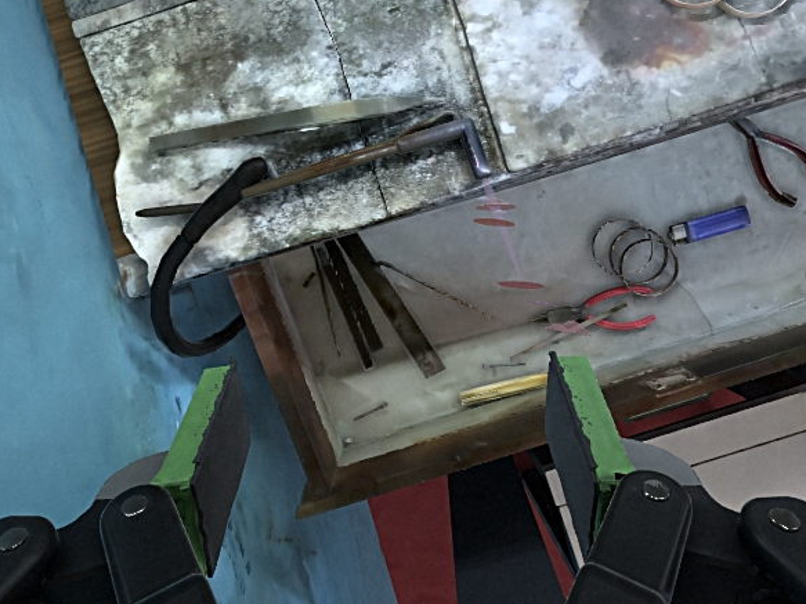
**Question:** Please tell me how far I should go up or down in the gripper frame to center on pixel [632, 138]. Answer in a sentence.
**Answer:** In the gripper's frame, the vertical correction needed to align with pixel [632, 138] is 0.036m down.

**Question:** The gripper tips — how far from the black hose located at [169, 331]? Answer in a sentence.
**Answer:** The fingertips are 0.395m from the black hose located at [169, 331].

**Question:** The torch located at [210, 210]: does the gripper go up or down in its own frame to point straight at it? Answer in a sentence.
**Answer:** For pointing at the torch located at [210, 210], the required vertical shift in the gripper's frame is down.

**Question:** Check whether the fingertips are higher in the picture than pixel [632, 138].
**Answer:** No.

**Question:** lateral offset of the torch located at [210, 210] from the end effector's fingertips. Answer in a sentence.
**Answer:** It's 0.144m to the left.

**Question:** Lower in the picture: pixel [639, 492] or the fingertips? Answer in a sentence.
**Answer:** In the picture, pixel [639, 492] appears lower than the fingertips.

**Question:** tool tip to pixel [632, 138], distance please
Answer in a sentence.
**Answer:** I estimate 0.391m.

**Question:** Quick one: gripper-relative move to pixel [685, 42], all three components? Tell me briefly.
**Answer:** Approximately 0.220m to the right, 0.036m up and 0.358m forward.

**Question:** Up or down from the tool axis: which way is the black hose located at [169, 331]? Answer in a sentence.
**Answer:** To aim directly at the black hose located at [169, 331], the end effector must shift, in its own frame, down.

